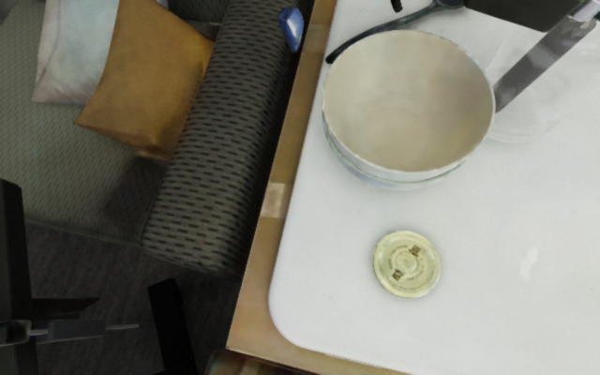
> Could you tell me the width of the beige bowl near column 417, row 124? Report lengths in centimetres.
15.0
